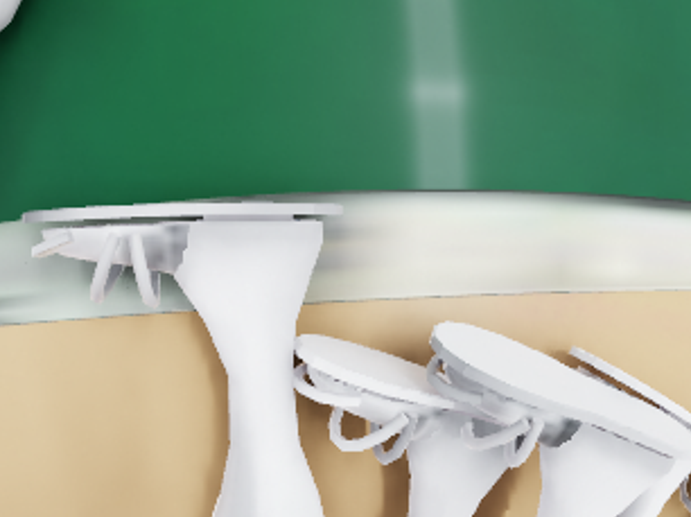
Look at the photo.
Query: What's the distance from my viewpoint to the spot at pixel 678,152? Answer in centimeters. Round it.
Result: Depth: 20 cm.
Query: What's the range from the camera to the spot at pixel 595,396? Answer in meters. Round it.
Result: 0.15 m or so.
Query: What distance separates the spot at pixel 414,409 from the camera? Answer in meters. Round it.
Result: Maybe 0.15 m.
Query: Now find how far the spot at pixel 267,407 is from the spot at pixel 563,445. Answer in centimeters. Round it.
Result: Roughly 9 cm.
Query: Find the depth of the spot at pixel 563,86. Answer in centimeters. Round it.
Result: Estimated at 19 cm.
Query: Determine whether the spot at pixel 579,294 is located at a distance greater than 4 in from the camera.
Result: Yes.
